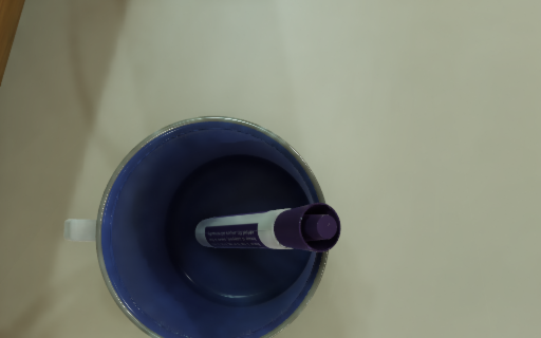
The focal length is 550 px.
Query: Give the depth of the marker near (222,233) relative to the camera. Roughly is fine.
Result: 27 centimetres
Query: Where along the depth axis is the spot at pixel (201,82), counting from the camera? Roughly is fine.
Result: 32 centimetres
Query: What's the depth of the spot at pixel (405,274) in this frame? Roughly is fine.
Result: 30 centimetres
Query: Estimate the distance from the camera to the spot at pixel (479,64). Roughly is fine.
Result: 31 centimetres
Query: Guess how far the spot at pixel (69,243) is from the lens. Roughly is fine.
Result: 32 centimetres
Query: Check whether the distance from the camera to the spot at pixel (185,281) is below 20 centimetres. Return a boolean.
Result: false
